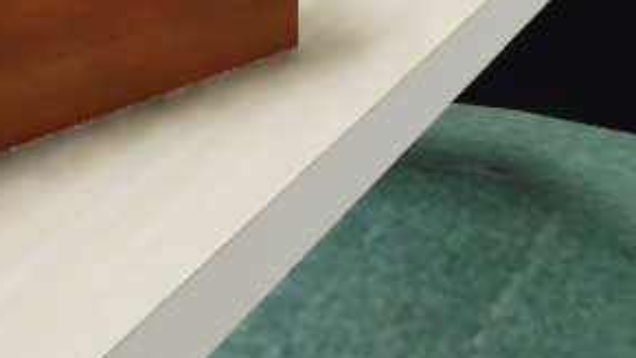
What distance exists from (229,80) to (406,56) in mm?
39

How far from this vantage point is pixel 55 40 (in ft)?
0.830

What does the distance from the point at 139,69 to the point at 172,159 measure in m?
0.024

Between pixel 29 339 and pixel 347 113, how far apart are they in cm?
8.8

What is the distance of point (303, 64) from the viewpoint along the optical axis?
0.955 ft

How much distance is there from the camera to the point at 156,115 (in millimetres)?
270

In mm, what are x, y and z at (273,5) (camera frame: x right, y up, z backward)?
(-9, 35, -287)

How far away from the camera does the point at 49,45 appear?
9.93 inches

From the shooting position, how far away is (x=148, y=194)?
24.3cm

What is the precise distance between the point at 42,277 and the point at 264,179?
0.045m

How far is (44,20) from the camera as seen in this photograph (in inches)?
9.83

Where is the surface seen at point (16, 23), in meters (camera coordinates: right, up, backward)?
(-0.051, 0.027, -0.246)

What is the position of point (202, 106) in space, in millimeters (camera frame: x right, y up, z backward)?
(-22, 14, -273)

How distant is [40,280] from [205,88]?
7.2 centimetres

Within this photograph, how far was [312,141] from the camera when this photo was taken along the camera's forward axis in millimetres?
261

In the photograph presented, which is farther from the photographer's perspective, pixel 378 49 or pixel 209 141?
pixel 378 49

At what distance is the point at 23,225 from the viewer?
23.4 centimetres

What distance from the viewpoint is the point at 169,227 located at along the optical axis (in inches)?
9.20

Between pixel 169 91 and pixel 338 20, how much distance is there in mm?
52
